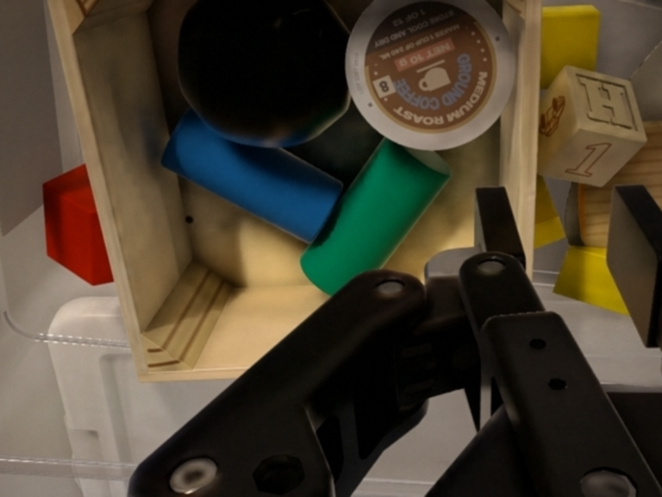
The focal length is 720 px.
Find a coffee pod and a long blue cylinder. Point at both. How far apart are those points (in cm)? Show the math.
Coffee pod: pixel (468, 65), depth: about 21.4 cm
Long blue cylinder: pixel (268, 172), depth: about 24.6 cm
Gap across the image: about 7.3 cm
Depth gap = 24.6 - 21.4 = 3.2 cm
Distance = sqrt(gap across the image^2 + depth gap^2) = sqrt(7.3^2 + 3.2^2) = 8.0 cm
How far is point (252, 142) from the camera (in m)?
0.223
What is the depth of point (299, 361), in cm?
10.3
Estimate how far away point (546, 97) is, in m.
0.276
